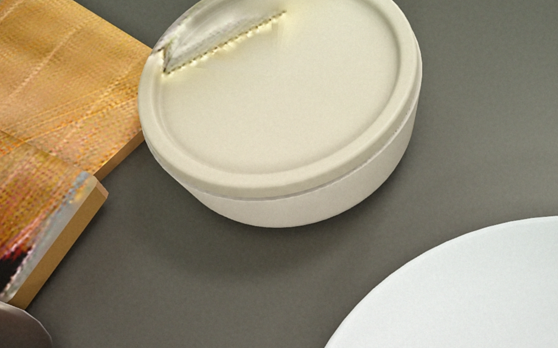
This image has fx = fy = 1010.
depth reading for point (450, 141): 0.458 m
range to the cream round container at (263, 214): 0.430 m
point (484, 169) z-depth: 0.445 m
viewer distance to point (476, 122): 0.461 m
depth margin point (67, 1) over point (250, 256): 0.117 m
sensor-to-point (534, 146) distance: 0.446 m
